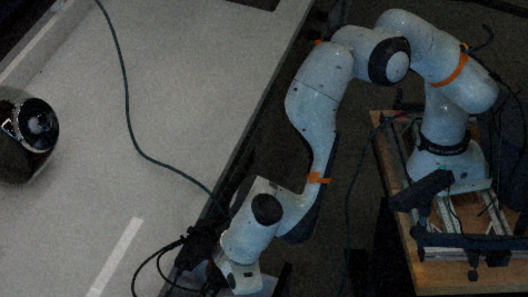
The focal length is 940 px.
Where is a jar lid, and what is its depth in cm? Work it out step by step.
Location: (39, 120)
Opposite edges: (36, 97), (36, 152)
Apparent size = 152 − 97 = 55 px
Physical size ≈ 12.9 cm
Distance from the camera = focal length × physical size ÷ apparent size = 940 × 12.9 ÷ 55 = 220.5 cm
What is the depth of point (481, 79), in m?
2.17
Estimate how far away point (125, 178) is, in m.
2.26
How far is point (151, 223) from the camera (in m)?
2.15
